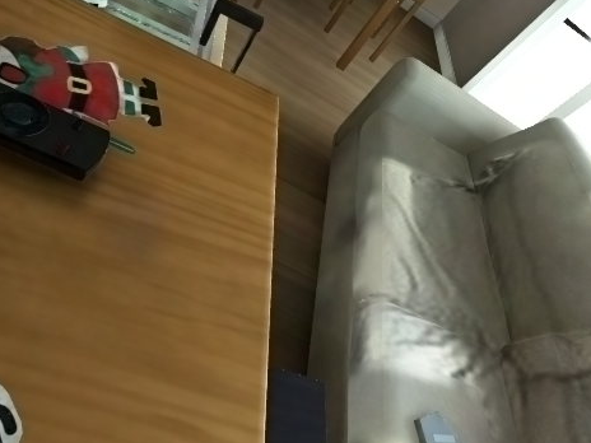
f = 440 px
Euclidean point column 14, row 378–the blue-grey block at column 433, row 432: 95.6cm
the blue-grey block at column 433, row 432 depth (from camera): 95.2cm
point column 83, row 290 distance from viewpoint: 19.9cm
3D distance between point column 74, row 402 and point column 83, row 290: 5.2cm
